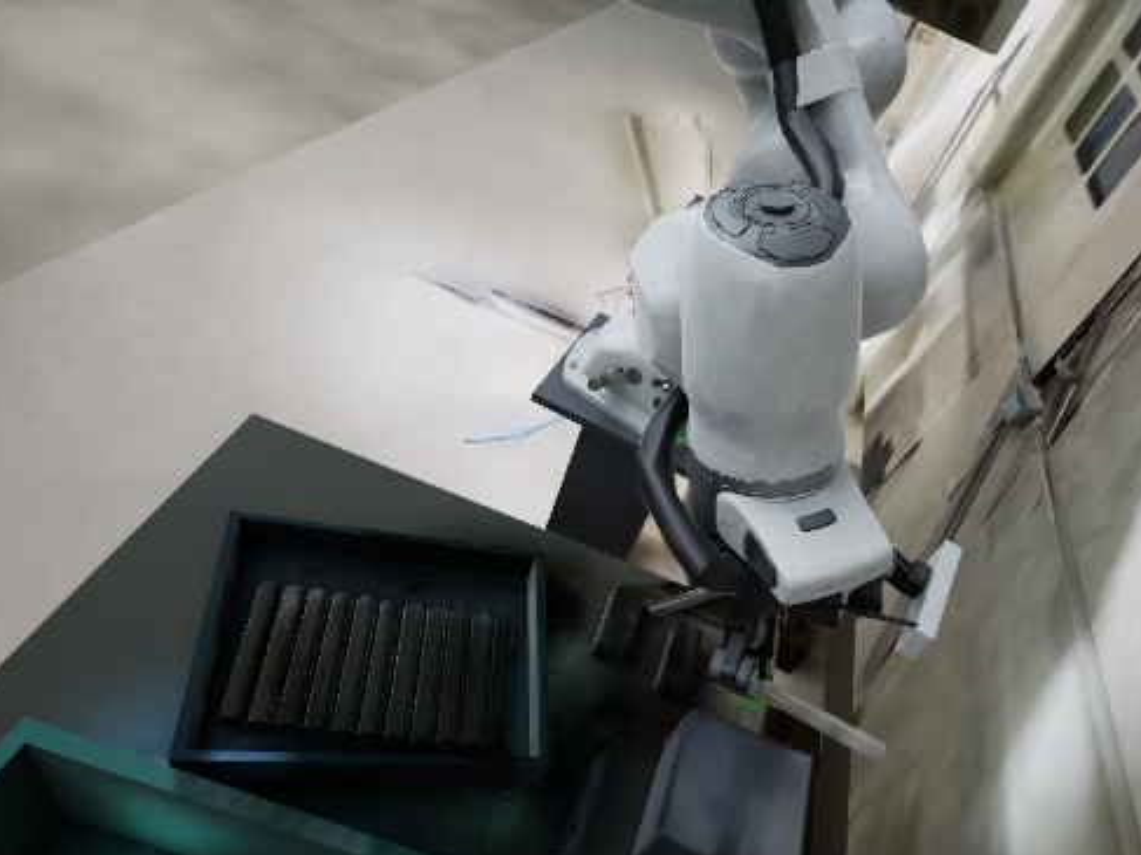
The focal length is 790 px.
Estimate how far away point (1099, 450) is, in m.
0.76
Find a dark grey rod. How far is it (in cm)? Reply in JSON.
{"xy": [315, 603], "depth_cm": 67.4}
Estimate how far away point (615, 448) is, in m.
0.97
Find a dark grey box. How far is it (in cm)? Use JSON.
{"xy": [722, 811], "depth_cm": 61.4}
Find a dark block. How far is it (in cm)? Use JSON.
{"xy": [626, 607], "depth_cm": 77.1}
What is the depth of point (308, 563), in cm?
71.6
